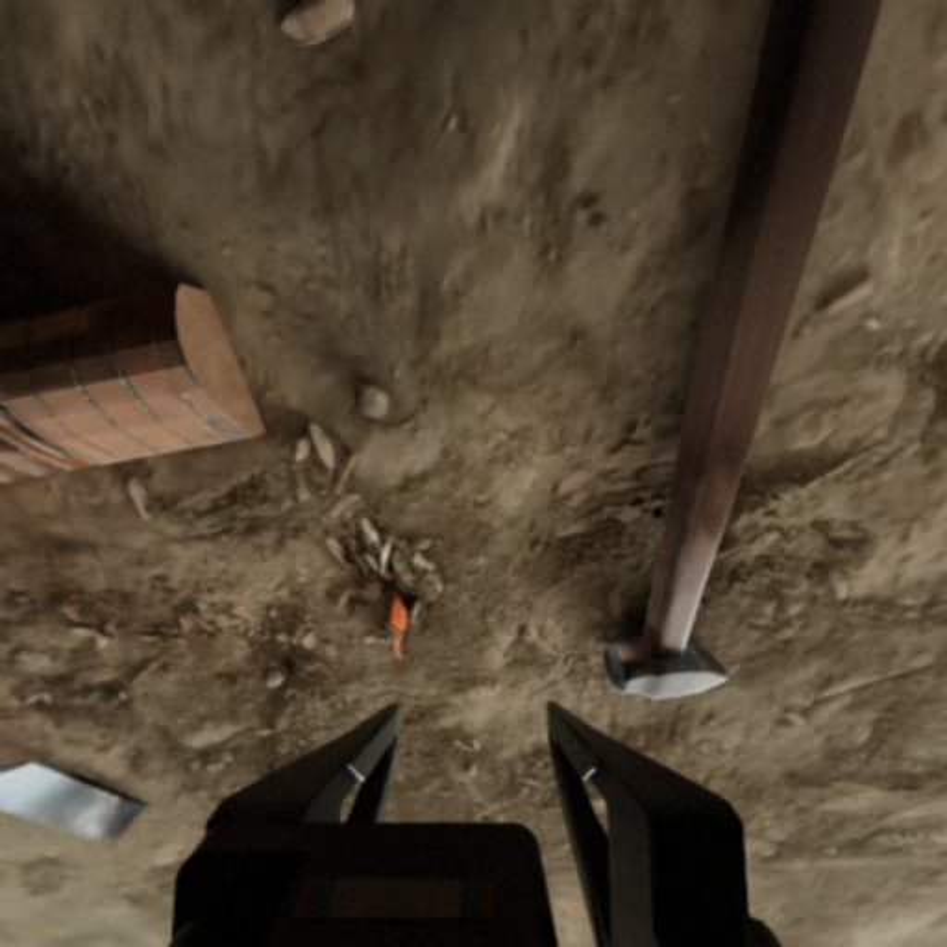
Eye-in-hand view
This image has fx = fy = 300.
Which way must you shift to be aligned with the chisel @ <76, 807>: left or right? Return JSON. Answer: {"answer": "left"}
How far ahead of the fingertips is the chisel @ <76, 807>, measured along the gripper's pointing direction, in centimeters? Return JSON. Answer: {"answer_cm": 13.2}
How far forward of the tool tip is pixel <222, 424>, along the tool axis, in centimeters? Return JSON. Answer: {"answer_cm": 0.6}
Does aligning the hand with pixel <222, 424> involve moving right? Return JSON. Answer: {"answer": false}
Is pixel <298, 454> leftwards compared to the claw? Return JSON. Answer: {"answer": true}
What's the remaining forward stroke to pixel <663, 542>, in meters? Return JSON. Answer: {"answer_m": 0.039}
